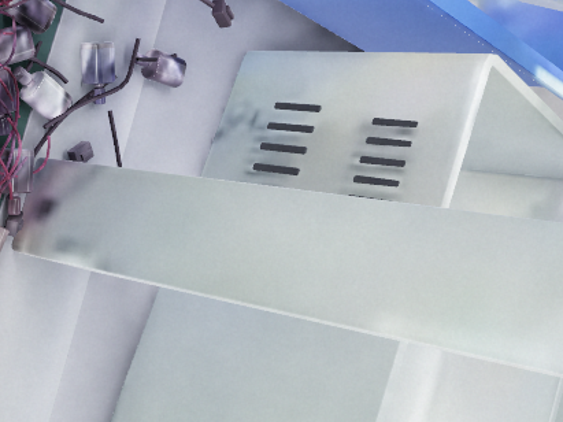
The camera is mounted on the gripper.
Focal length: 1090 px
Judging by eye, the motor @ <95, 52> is 497 mm from the camera.
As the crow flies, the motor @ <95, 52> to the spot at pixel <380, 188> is 144 mm.
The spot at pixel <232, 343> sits 512 mm from the camera.
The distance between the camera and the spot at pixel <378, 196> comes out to 489 mm.
